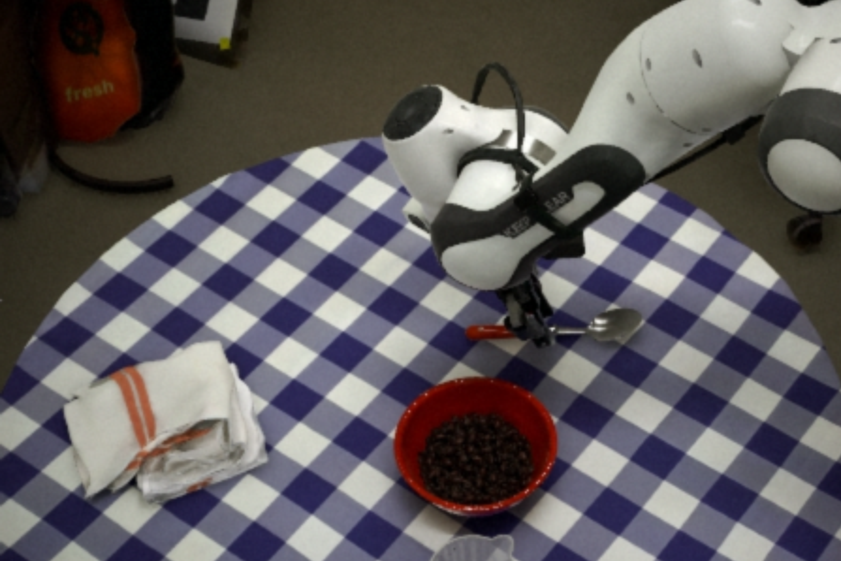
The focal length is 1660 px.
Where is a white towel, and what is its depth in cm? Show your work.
Position in the image: (174, 448)
Endpoints: (73, 459), (251, 397)
Size in the image = sqrt((251 - 73)^2 + (459 - 397)^2) = 188 px
Real size: about 19.4 cm
Depth = focal length * real size / size in the image = 1660 * 19.4 / 188 = 171.3 cm
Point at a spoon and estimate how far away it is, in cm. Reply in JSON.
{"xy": [631, 319], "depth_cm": 181.6}
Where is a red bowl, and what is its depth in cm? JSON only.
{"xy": [411, 422], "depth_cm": 169.4}
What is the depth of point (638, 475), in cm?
170.2
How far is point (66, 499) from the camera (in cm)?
170.1
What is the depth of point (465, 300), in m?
1.862
